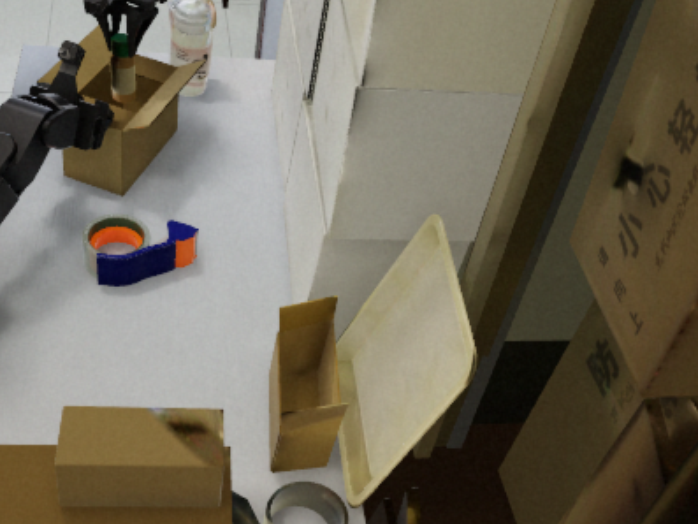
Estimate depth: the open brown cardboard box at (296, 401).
Roughly 1.21 m from the viewpoint.
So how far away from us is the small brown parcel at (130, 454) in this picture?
Roughly 0.89 m from the viewpoint.
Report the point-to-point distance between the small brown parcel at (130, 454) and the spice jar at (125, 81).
Looks like 0.69 m.
